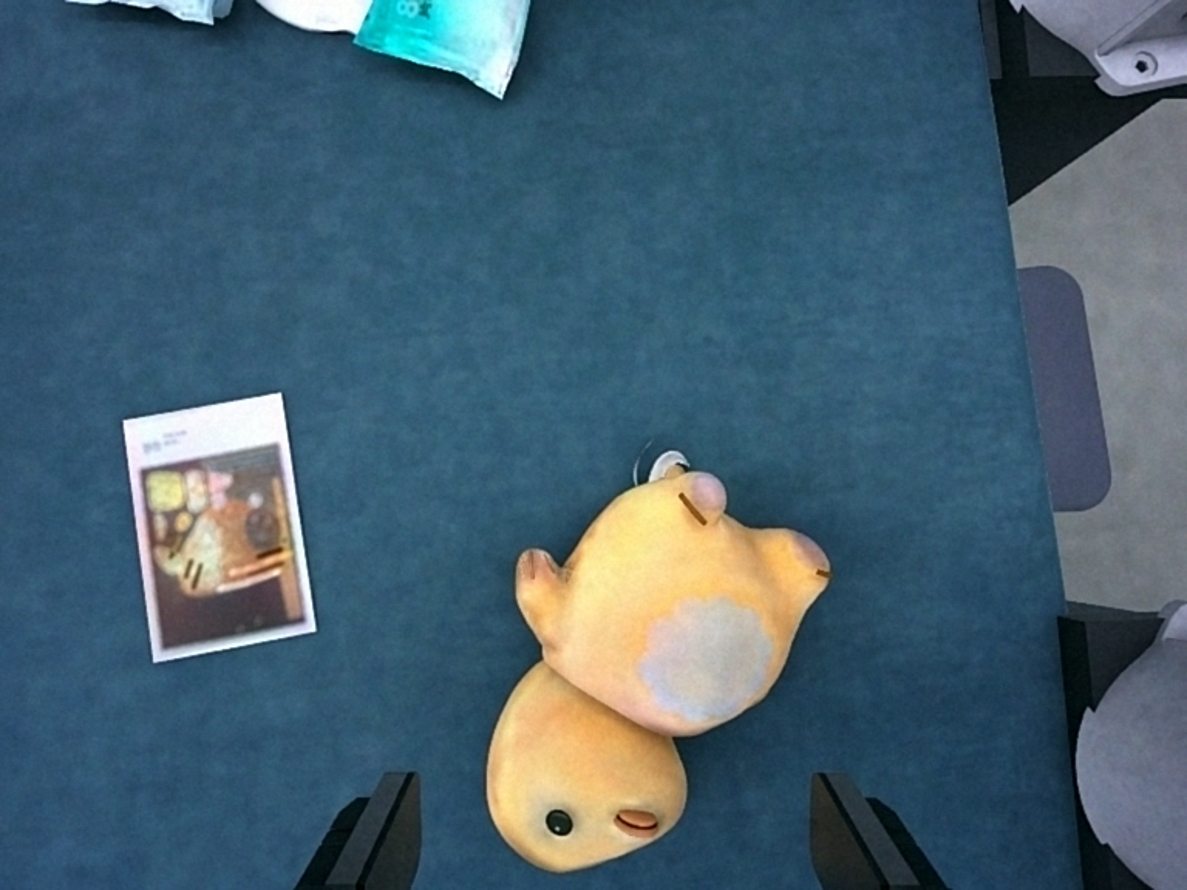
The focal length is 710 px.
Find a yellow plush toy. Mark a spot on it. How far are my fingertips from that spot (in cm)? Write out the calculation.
Where the fingertips would meet: at (614, 795), depth ≈ 16.2 cm
Yellow plush toy: at (563, 754), depth ≈ 33.1 cm
Ahead = object depth − fingertip depth = 33.1 − 16.2 = 16.9 cm
Right of the fingertips ≈ -1.9 cm
Down from the fingertips ≈ 6.4 cm
Distance = √(ahead² + right² + down²) = √(16.9² + (-1.9)² + 6.4²) = 18.2 cm
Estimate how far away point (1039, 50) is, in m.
0.442
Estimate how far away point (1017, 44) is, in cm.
45.1
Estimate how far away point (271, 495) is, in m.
0.417
